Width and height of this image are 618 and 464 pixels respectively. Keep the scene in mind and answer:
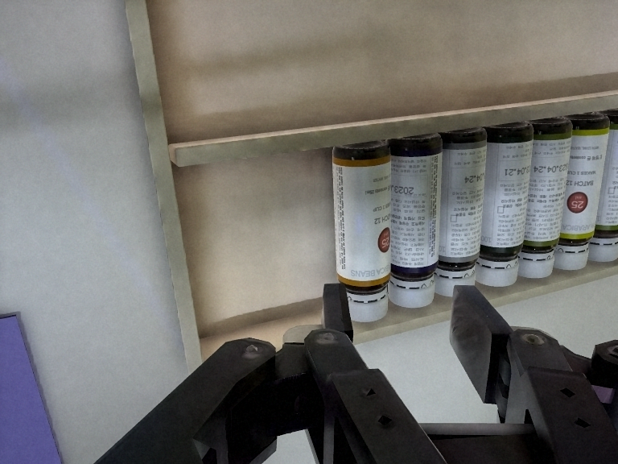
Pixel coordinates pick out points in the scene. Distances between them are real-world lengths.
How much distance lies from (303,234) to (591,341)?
225 millimetres

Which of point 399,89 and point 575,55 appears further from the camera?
point 575,55

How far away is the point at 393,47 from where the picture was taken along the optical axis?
21.1cm

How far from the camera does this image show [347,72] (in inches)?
8.13

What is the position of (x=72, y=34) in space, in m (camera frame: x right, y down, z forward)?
(-0.081, -0.068, 0.169)

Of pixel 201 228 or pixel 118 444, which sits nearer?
pixel 118 444

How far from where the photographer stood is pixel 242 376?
0.106m

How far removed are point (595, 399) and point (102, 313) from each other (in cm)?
17.6

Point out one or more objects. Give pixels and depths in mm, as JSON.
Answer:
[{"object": "white bottle", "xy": [361, 249], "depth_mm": 207}]

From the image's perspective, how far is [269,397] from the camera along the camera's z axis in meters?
0.115

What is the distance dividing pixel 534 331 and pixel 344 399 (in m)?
0.062

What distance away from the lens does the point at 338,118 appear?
211 mm

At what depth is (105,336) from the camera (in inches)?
8.10

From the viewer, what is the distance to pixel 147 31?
0.497 feet

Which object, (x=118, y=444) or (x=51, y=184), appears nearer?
(x=118, y=444)

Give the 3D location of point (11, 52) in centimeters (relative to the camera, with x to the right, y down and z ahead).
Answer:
(-9.9, -6.0, 16.5)

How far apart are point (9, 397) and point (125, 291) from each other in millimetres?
61

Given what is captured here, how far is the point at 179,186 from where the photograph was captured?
195mm
